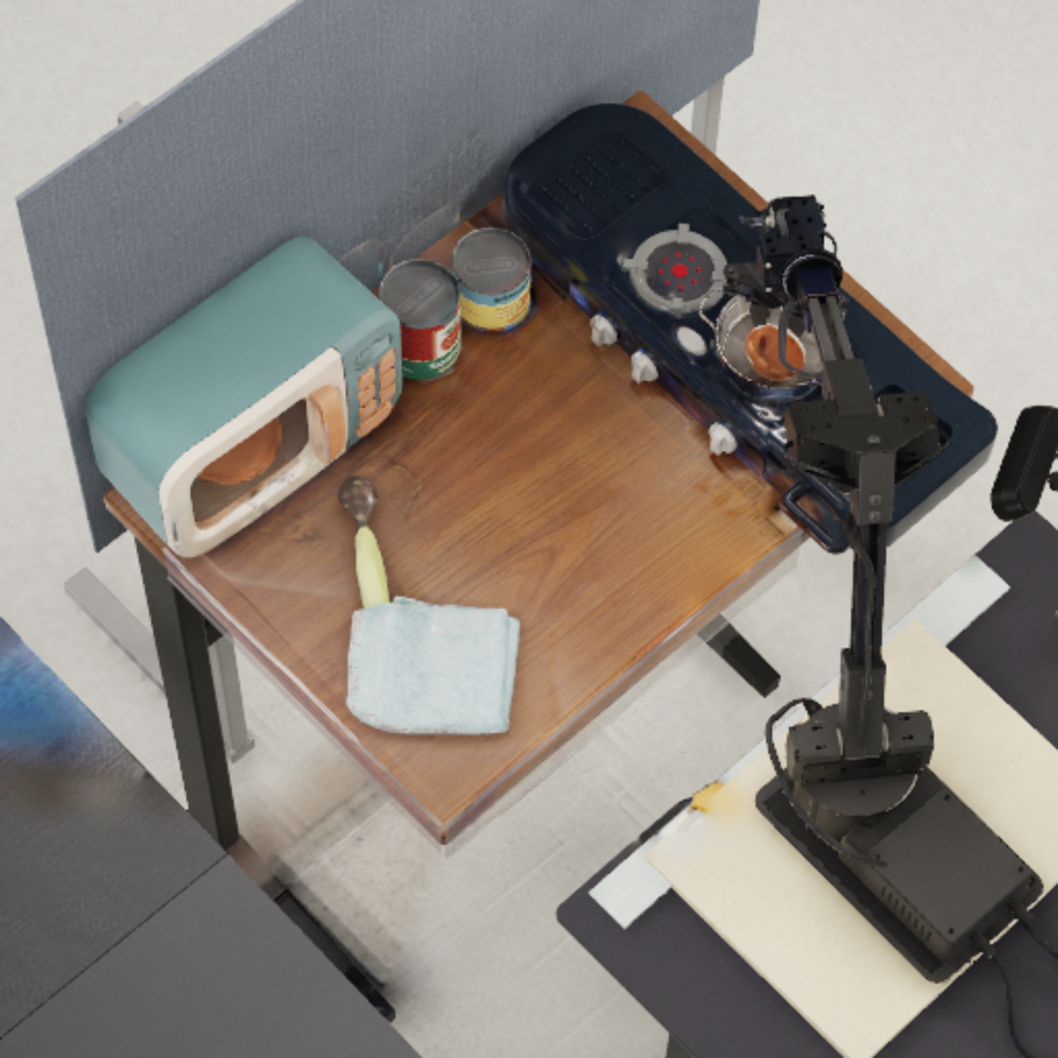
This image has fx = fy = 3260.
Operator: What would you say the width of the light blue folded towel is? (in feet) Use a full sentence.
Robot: The physical width of the light blue folded towel comes out to 0.4 ft.
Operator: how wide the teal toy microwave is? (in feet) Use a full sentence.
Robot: The real-world width of the teal toy microwave is close to 0.8 ft.
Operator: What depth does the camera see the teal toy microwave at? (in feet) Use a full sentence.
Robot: The distance from the camera to the teal toy microwave comes out to 8.1 ft.
